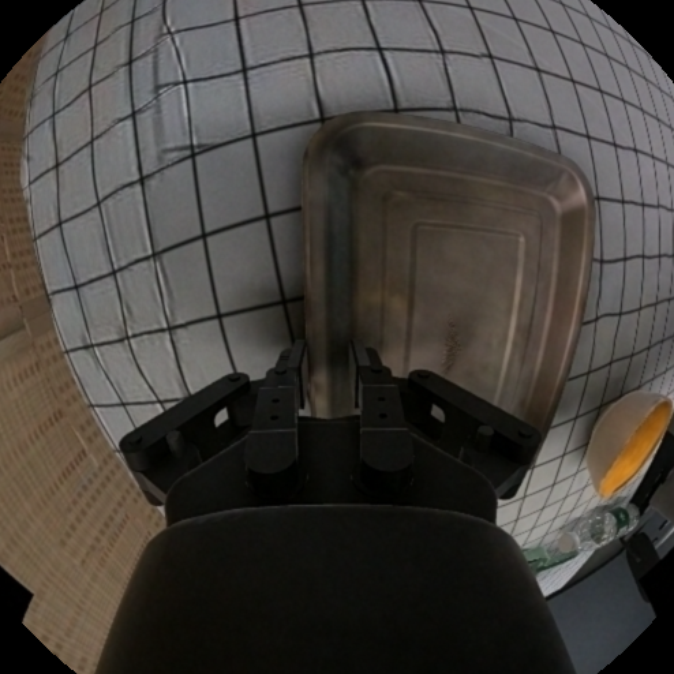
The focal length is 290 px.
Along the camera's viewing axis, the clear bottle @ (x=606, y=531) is 9.2 inches out.
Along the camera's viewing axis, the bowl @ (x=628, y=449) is 6.0 inches out.
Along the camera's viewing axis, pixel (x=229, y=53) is 4.1 inches out.
